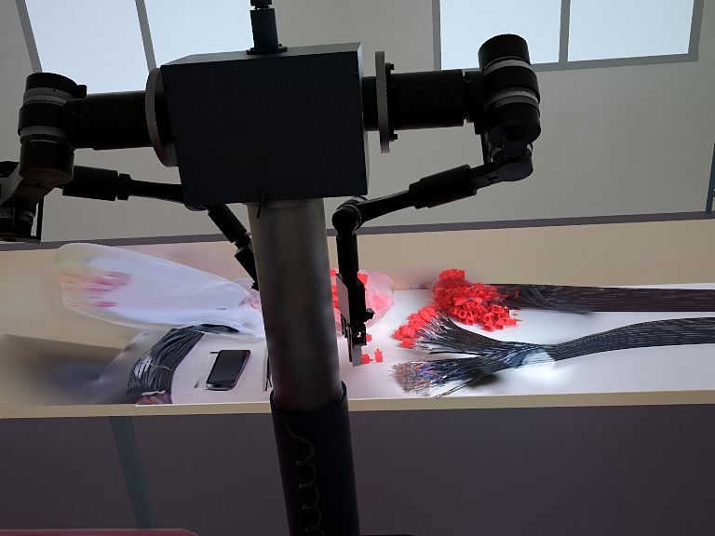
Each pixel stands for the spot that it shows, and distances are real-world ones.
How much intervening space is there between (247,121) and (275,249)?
0.752ft

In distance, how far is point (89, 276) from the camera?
213.2cm

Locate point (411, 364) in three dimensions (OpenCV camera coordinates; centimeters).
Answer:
(12.8, 23.1, 159.5)

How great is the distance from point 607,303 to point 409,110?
99.7cm

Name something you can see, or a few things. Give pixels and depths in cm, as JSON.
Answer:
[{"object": "black cables", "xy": [181, 341], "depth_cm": 177.2}, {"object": "white plastic bag", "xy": [184, 294], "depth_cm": 192.8}, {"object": "black smartphone", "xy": [233, 365], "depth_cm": 165.3}]

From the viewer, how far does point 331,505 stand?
1.37 metres

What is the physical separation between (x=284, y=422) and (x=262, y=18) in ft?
2.35

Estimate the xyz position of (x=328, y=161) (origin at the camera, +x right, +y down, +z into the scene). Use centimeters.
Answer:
(-4.7, -17.1, 106.7)

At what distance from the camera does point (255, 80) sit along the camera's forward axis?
3.354ft

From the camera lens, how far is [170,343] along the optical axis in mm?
1755

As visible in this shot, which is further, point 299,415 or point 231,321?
point 231,321

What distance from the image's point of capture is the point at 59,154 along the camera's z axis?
43.84 inches

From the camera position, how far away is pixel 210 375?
1.62 meters

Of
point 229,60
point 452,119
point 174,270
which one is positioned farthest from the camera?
point 174,270

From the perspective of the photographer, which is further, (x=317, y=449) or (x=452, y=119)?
(x=317, y=449)

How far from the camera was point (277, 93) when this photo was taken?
1.03 meters

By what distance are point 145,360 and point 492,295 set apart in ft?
3.05

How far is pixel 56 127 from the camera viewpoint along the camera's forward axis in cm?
111.7
